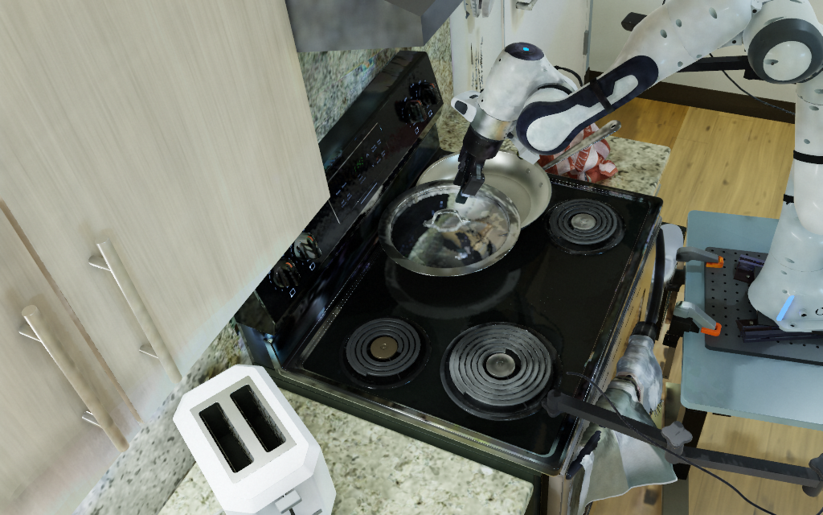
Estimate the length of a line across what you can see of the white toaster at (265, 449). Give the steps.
Physical span ≈ 17.7 cm
Edges: (208, 482), (306, 426)
Apparent span = √((306 - 208)² + (482 - 426)²) = 113 px
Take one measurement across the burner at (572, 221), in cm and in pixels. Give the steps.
Physical span ≈ 14.9 cm
Edges: (549, 221), (617, 221)
Apparent span = 617 - 549 = 68 px
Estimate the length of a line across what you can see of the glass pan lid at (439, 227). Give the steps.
Physical span ≈ 31.4 cm
Edges: (377, 227), (520, 227)
Apparent span = 520 - 377 = 143 px
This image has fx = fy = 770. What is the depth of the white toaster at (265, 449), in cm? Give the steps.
Distance from the camera = focal length × physical span / apparent span = 770 × 17.7 / 113 = 120.6 cm
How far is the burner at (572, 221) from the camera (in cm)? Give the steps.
Distance from the camera = focal length × physical span / apparent span = 770 × 14.9 / 68 = 168.7 cm
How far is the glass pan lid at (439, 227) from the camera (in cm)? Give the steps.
Distance from the camera = focal length × physical span / apparent span = 770 × 31.4 / 143 = 169.1 cm
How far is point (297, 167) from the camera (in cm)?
98.1
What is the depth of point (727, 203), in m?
3.055
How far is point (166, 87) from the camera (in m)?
0.737
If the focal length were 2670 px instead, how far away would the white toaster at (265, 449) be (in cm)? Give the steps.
Distance from the camera = focal length × physical span / apparent span = 2670 × 17.7 / 113 = 418.2 cm
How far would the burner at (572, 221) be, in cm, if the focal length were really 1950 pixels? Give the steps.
Distance from the camera = focal length × physical span / apparent span = 1950 × 14.9 / 68 = 427.3 cm
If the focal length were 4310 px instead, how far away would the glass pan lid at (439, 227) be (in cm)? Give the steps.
Distance from the camera = focal length × physical span / apparent span = 4310 × 31.4 / 143 = 946.4 cm
